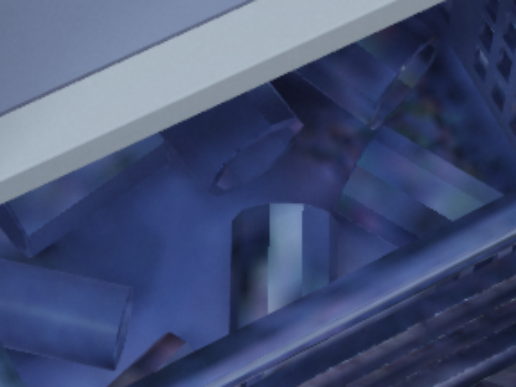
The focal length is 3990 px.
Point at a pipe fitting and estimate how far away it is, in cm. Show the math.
Location: (58, 324)
Edges: (36, 354), (55, 270)
Span in the image = √((55 - 36)² + (354 - 270)²) = 86 px
Real span ≈ 4.0 cm
Depth = focal length · real span / span in the image = 3990 · 4.0 / 86 = 185.6 cm
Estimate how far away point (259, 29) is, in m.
1.483
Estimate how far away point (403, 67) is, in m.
1.868
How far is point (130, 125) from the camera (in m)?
1.472
